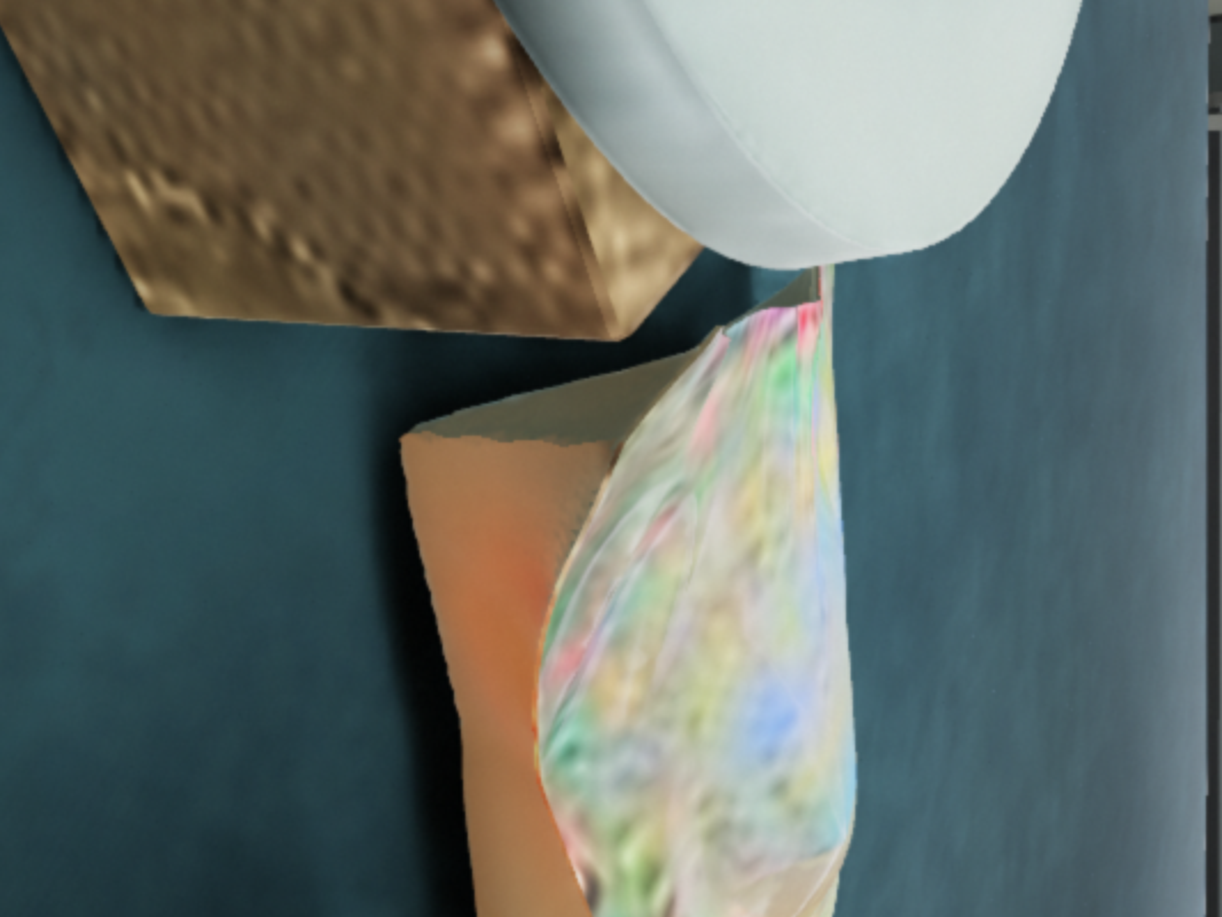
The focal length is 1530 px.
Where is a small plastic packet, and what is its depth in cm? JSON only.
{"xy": [604, 727], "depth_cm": 17.4}
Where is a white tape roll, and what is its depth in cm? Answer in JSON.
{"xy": [837, 58], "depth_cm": 11.3}
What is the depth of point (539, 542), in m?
0.161
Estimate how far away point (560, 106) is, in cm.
10.5
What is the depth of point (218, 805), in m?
0.163
